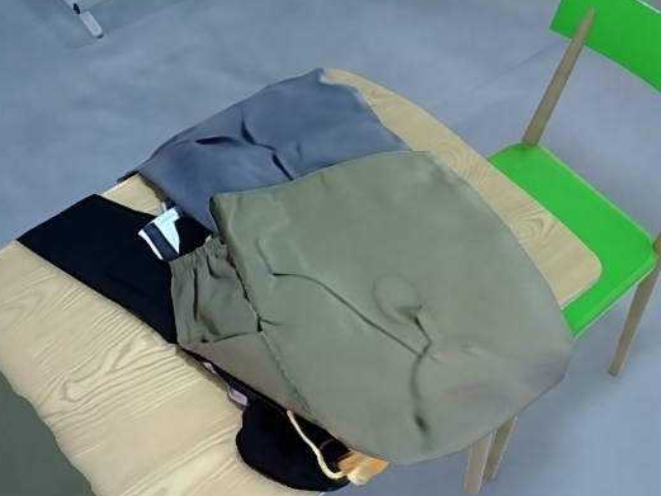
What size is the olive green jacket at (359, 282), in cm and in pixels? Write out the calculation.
Real size: about 54.8 cm
Edge pixels: (215, 194), (542, 394)
Size in pixels = sqrt((542 - 215)^2 + (394 - 194)^2) = 383 px
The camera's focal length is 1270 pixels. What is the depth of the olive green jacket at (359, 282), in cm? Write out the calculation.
Distance from the camera = focal length * real size / size in pixels = 1270 * 54.8 / 383 = 181.7 cm
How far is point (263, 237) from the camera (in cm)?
183.4
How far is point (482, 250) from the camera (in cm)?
184.1
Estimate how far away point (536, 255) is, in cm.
197.9
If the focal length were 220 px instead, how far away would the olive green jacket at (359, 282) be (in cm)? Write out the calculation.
Distance from the camera = focal length * real size / size in pixels = 220 * 54.8 / 383 = 31.5 cm
